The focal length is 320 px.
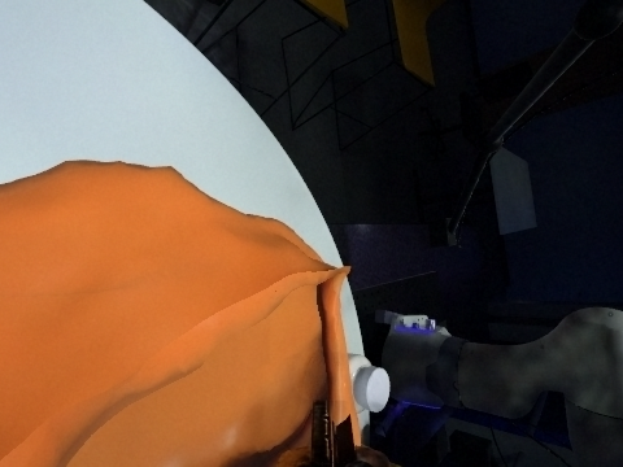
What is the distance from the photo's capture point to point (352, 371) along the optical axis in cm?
31.2

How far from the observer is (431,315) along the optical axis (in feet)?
2.81

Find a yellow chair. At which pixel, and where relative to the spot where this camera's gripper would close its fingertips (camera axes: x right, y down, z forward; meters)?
(336, 9), offset (0.085, -0.890, 1.009)

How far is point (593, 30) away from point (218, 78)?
13.22 inches

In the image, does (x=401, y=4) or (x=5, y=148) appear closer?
(x=5, y=148)

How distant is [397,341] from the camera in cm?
62.5

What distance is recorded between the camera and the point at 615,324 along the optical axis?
408 mm

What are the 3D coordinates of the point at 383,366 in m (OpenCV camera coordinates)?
(0.141, 0.257, 0.615)

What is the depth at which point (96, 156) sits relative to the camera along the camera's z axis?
9.86 inches

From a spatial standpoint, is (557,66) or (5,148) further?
(557,66)

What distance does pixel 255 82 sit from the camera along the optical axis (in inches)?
70.11

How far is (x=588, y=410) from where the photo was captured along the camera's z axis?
0.42 m

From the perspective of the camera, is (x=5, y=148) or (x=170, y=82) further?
(x=170, y=82)

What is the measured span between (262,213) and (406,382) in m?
0.45

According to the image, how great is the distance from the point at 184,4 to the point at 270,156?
1617mm

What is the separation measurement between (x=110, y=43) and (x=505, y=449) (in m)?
2.08

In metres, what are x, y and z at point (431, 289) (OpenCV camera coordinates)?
(0.333, 0.155, 0.873)

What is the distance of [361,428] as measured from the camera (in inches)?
16.79
